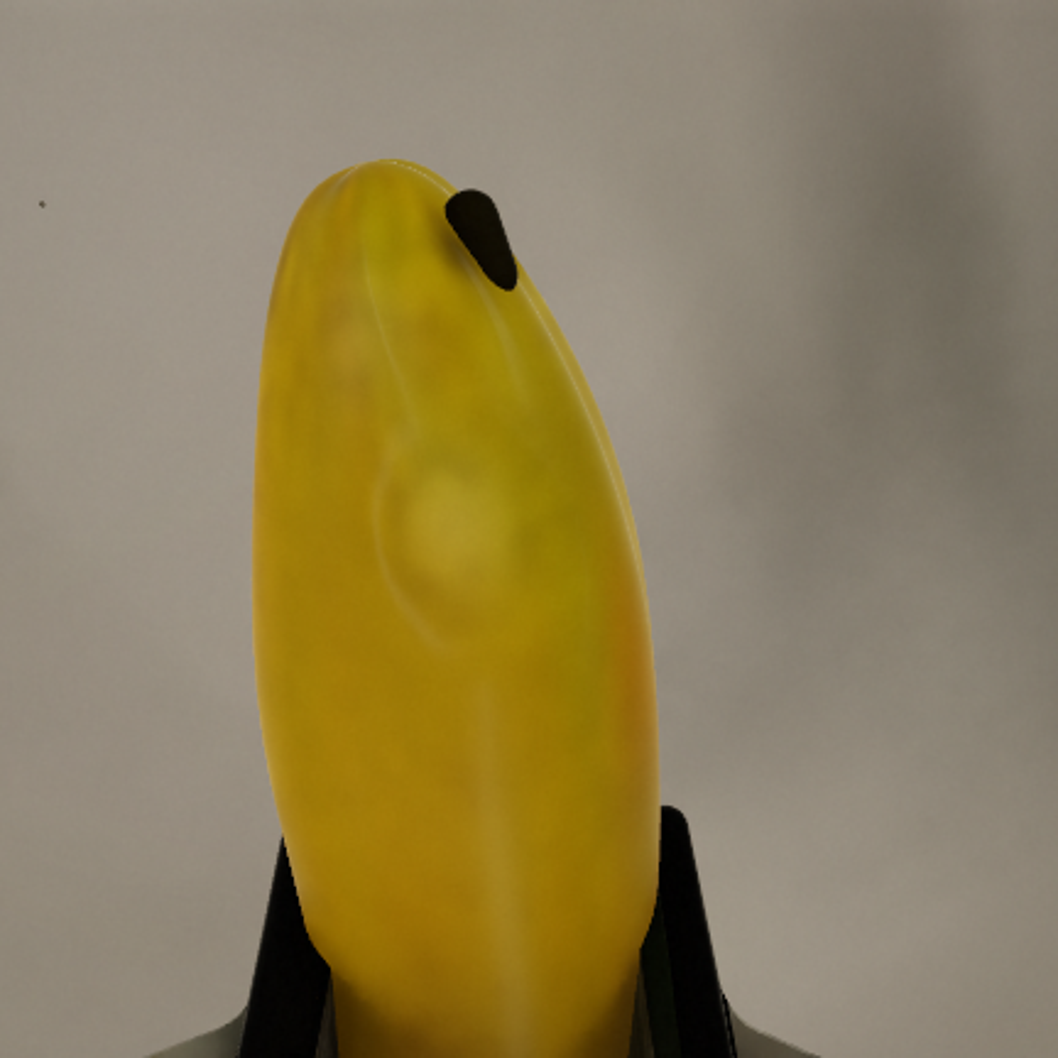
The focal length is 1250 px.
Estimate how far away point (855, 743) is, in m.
0.36
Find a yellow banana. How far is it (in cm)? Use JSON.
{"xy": [498, 571], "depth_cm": 8.3}
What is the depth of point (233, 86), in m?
0.25
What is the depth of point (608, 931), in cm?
10.6
